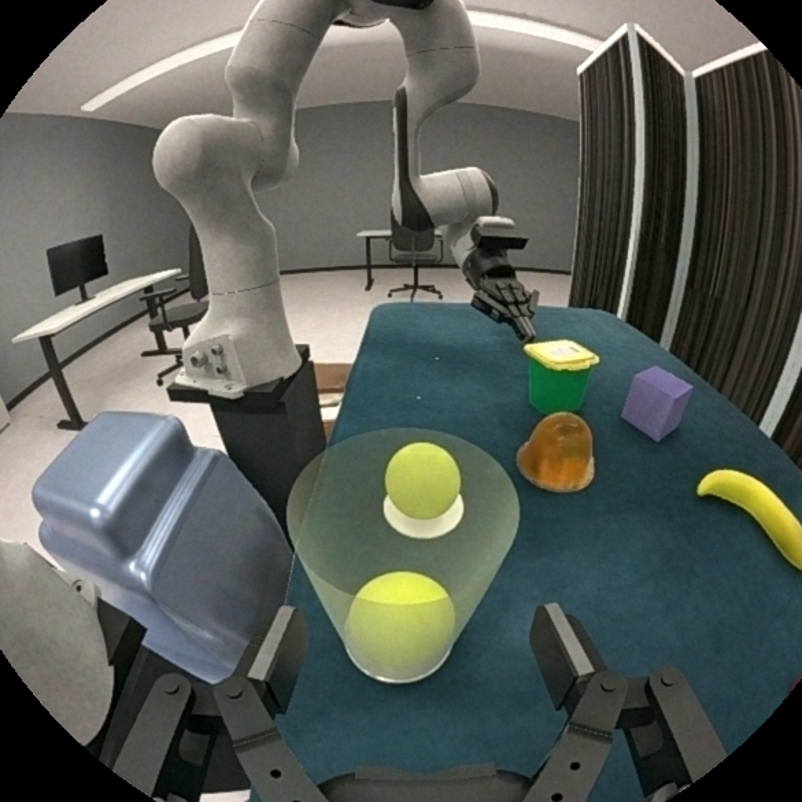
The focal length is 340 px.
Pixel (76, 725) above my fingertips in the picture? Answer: no
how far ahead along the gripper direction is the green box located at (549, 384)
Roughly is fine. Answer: roughly 30 centimeters
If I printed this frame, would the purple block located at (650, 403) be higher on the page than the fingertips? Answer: yes
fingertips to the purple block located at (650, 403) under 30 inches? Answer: yes
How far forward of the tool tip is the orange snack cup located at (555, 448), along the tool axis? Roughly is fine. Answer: roughly 20 centimeters
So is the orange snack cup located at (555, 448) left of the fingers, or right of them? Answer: right
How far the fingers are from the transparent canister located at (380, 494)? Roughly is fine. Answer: roughly 6 centimeters
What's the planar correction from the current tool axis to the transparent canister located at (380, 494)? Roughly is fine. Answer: 2 centimeters to the left, then 3 centimeters up
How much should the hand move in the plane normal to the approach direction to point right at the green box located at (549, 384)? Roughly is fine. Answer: 17 centimeters to the right, then 6 centimeters up
